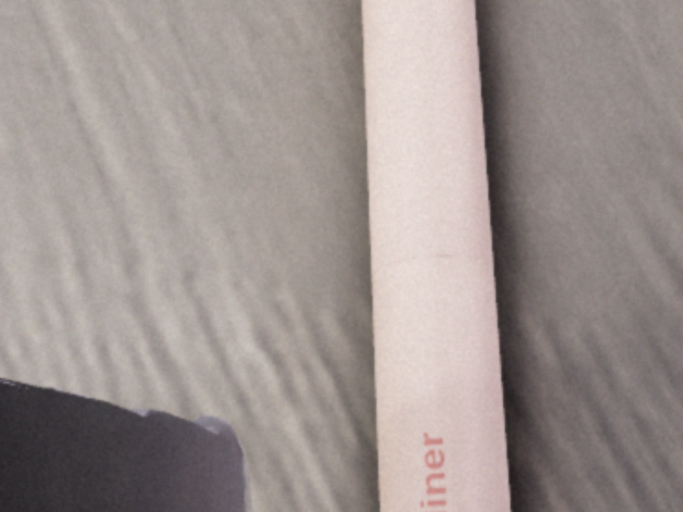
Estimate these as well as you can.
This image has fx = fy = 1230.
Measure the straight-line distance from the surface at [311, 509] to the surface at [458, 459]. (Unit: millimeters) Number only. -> 19
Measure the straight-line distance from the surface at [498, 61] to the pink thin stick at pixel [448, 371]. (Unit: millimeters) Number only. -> 42
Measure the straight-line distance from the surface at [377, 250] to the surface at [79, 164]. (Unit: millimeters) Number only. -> 36
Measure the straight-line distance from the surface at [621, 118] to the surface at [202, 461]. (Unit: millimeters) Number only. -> 85
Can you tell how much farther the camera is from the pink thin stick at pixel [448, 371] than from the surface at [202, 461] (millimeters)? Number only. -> 48
